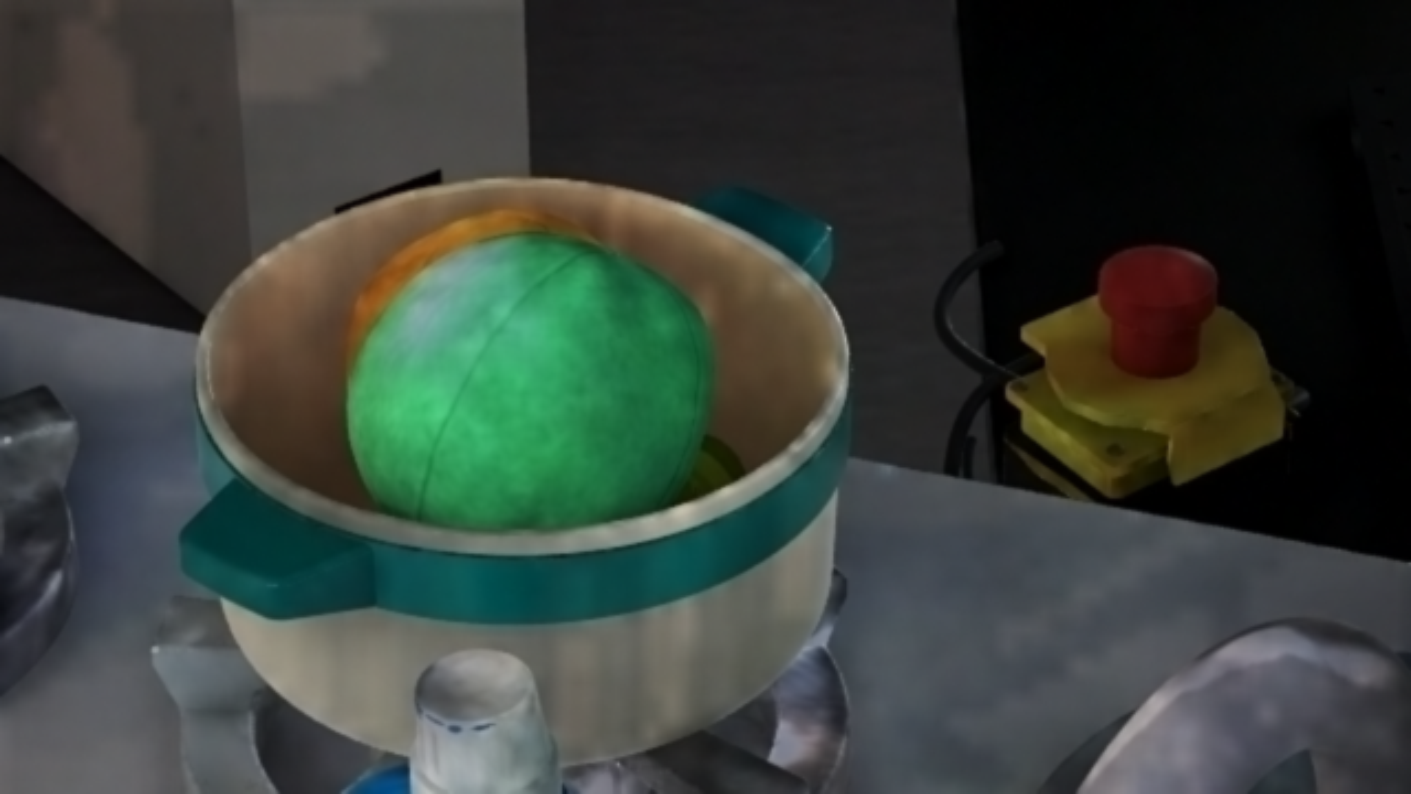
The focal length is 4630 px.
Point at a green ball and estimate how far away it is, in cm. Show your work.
Position in the image: (512, 389)
Edges: (351, 380), (713, 380)
Apparent size = 713 - 351 = 362 px
Physical size ≈ 6.6 cm
Depth = focal length * physical size / apparent size = 4630 * 6.6 / 362 = 84.4 cm
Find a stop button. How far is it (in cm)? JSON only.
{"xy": [1171, 411], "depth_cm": 152.0}
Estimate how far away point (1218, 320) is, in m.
1.566
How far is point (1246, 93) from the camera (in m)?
1.810
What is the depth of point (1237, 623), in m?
0.947
